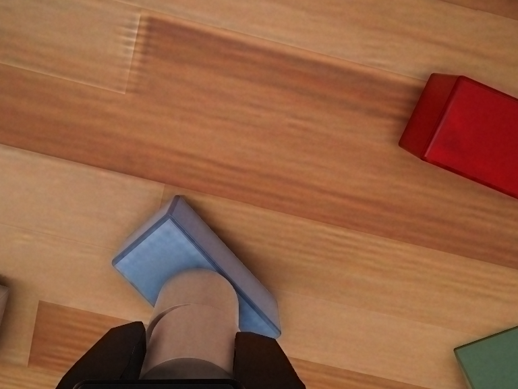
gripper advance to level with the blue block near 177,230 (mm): 38
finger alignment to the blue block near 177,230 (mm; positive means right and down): [-9, -27]
